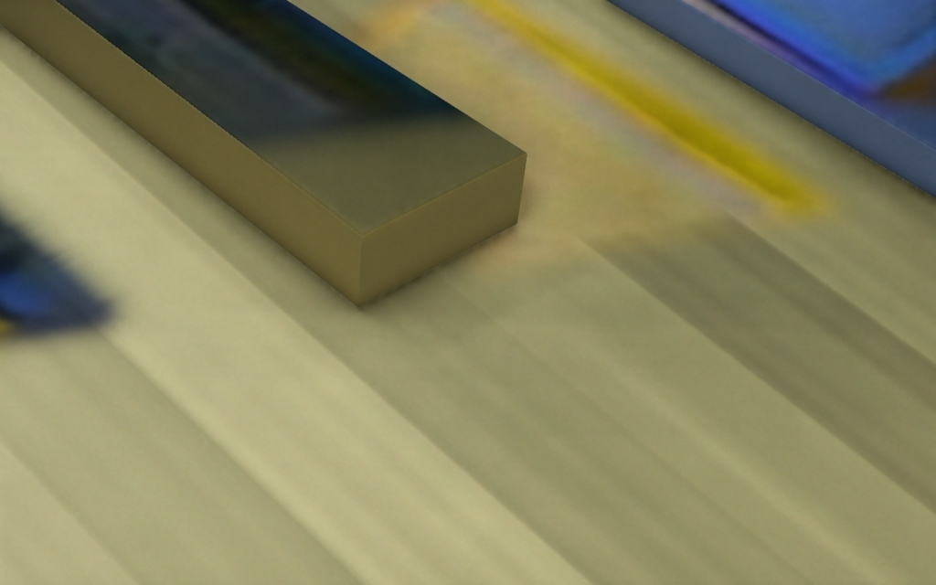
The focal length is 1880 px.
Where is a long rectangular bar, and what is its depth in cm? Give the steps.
Location: (319, 164)
Endpoints: (201, 184), (326, 25)
Span in pixels = √((326 − 201)² + (184 − 25)²) = 202 px
True span ≈ 4.0 cm
Distance from the camera = focal length × true span / span in pixels = 1880 × 4.0 / 202 = 37.2 cm
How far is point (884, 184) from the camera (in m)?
0.380
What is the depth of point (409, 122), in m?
0.351
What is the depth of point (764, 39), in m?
0.390
